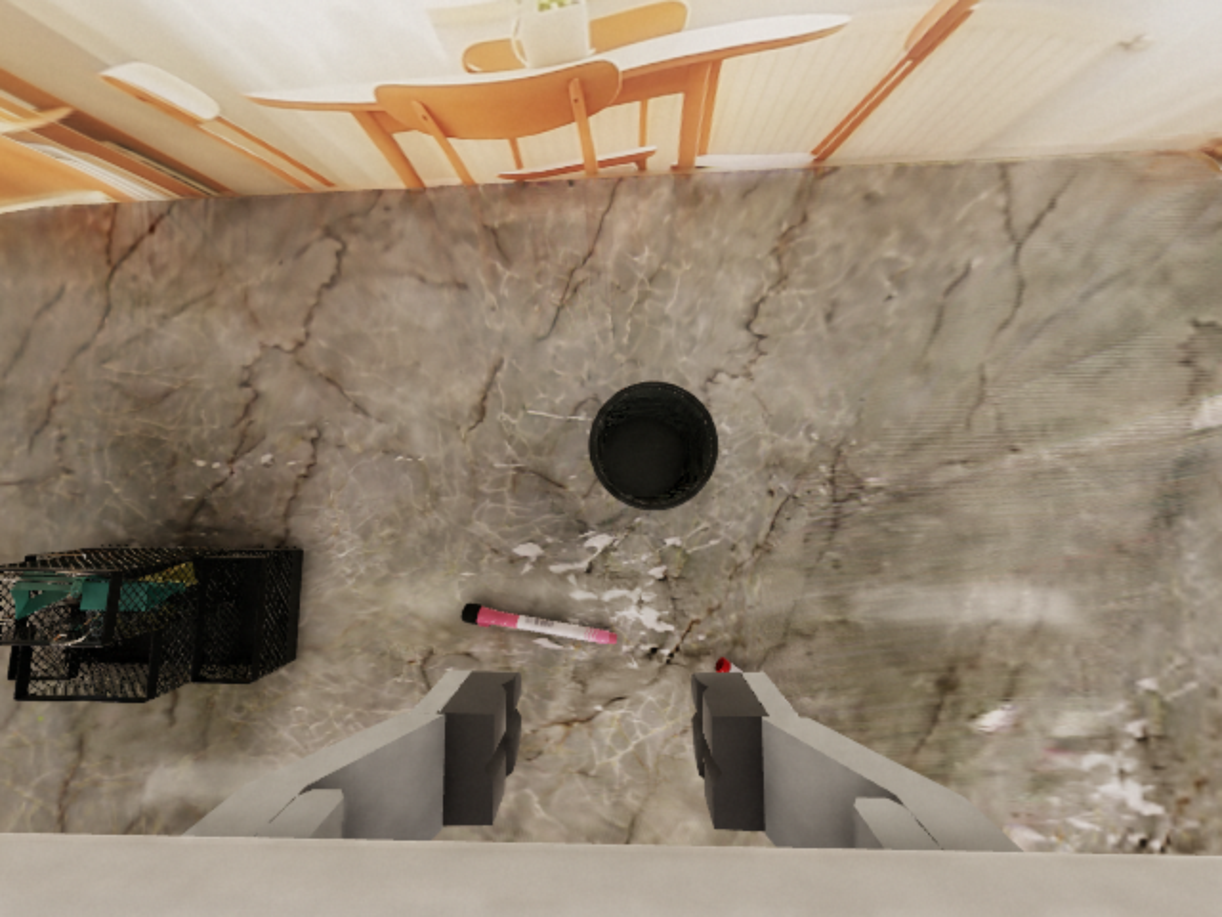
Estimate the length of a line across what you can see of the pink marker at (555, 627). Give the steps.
Real span ≈ 8.9 cm
Edges: (517, 621), (616, 639)
Span in the image = √((616 - 517)² + (639 - 621)²) = 101 px
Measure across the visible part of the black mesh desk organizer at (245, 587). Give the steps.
Real span ≈ 13.2 cm
Edges: (151, 546), (151, 699)
Span in the image = 699 - 546 = 153 px
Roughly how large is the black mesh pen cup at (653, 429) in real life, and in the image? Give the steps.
Real span ≈ 8.9 cm
Edges: (653, 380), (653, 510)
Span in the image = 510 - 380 = 130 px
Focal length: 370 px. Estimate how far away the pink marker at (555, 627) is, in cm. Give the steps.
Distance from the camera = focal length × real span / span in the image = 370 × 8.9 / 101 = 32.6 cm
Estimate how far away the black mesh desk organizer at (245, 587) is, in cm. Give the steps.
Distance from the camera = focal length × real span / span in the image = 370 × 13.2 / 153 = 31.9 cm
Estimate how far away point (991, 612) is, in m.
0.332
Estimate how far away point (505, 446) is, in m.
0.351
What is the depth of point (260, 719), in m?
0.334
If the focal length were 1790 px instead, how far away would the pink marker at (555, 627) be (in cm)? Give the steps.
Distance from the camera = focal length × real span / span in the image = 1790 × 8.9 / 101 = 157.7 cm
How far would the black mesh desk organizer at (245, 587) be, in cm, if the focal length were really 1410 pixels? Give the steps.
Distance from the camera = focal length × real span / span in the image = 1410 × 13.2 / 153 = 121.6 cm
